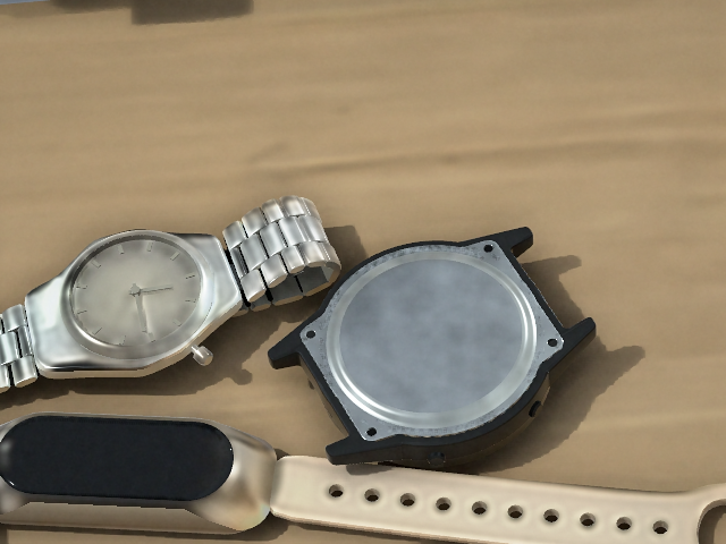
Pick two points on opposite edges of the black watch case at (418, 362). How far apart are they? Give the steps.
True size: about 5.0 cm
Opposite edges: (332, 420), (535, 285)
Size in the image = sqrt((535 - 332)^2 + (420 - 285)^2) = 244 px
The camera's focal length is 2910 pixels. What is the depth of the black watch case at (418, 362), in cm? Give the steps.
Depth = focal length * true size / size in the image = 2910 * 5.0 / 244 = 59.6 cm
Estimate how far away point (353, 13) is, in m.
0.644
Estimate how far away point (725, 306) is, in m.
0.593
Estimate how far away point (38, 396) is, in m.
0.595
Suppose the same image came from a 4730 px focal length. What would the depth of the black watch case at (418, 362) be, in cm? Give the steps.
Depth = focal length * true size / size in the image = 4730 * 5.0 / 244 = 96.9 cm
